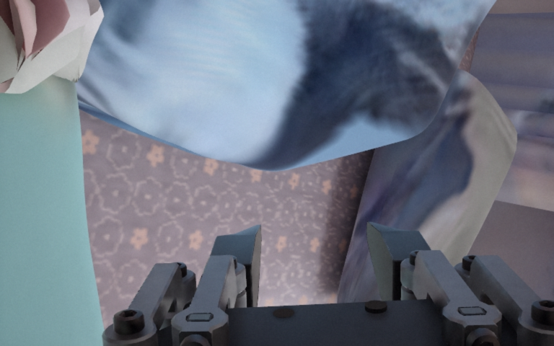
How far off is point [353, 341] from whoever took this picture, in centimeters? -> approx. 12.7 centimeters
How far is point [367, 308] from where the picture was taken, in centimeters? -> approx. 14.0 centimeters
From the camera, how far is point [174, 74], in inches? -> approx. 22.6 inches
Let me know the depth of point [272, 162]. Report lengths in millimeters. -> approx. 777 millimeters
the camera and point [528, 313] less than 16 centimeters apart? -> yes
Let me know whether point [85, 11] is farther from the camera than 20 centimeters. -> yes
